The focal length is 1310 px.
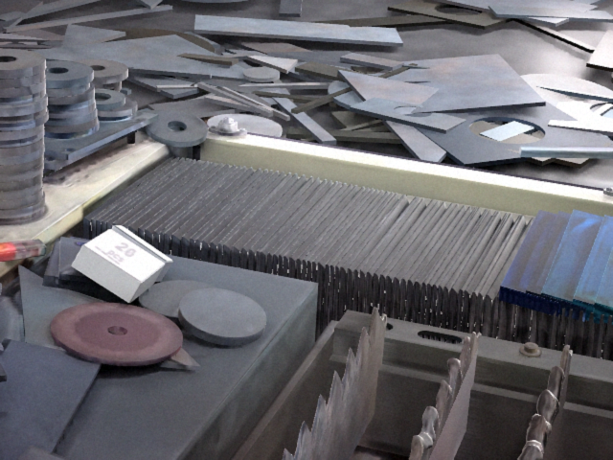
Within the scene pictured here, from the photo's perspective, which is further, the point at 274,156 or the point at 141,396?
the point at 274,156

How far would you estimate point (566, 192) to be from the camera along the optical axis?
140.7cm

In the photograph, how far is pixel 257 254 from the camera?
1249 millimetres

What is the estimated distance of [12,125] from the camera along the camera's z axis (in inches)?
47.38

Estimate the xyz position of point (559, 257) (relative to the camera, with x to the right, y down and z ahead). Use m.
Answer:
(0.240, 0.026, 1.244)

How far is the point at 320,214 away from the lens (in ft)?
4.411

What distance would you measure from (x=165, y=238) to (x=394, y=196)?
0.870ft

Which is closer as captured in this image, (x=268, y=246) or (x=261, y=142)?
(x=268, y=246)

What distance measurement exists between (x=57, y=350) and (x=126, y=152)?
1.443 ft

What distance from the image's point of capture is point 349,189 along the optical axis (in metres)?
1.412

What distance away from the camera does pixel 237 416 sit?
3.418 feet

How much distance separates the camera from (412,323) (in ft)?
3.905

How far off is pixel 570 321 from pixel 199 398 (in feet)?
1.183

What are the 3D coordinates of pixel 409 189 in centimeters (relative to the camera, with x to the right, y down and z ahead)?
(11.4, -4.5, 145.1)

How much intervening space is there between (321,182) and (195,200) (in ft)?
0.582

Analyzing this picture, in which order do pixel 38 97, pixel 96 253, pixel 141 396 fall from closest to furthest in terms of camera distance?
pixel 141 396
pixel 96 253
pixel 38 97

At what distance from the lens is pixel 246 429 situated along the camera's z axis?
3.518ft
